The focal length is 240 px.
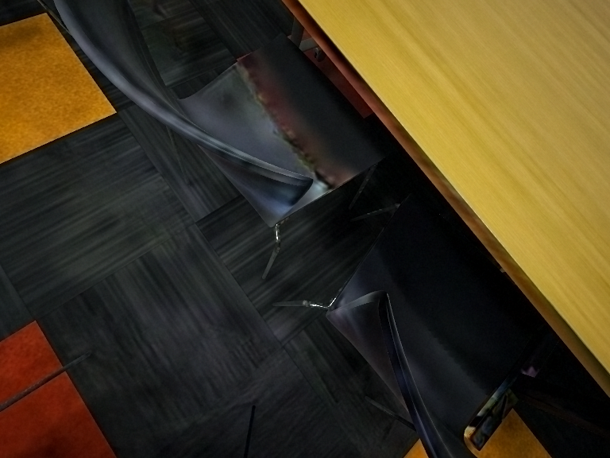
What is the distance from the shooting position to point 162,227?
970mm

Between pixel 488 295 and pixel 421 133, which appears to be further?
pixel 488 295

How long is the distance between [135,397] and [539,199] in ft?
3.93

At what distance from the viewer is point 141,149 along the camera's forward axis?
1030 mm

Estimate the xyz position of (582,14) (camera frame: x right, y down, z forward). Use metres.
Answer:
(0.474, -0.365, 0.410)

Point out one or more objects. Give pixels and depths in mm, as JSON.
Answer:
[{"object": "chair", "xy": [295, 109], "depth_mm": 684}]

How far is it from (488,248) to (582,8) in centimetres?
48.9

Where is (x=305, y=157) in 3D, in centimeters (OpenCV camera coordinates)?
(0.1, -19.7, 65.7)

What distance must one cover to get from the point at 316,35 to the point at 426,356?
2.298ft

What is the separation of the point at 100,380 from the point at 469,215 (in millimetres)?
1174

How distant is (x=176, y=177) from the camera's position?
1.03m

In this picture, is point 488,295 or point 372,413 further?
point 372,413

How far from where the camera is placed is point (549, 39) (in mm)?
381

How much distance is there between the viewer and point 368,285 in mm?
588

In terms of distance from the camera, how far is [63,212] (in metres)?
0.93

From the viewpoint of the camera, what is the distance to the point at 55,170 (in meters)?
0.96

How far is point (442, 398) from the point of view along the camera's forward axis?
554 mm

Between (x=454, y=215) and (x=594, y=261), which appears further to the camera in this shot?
(x=454, y=215)
